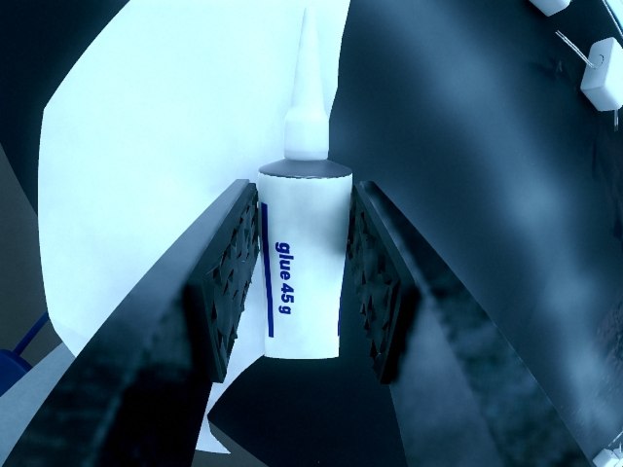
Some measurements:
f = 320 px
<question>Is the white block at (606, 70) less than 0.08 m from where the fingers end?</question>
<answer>nope</answer>
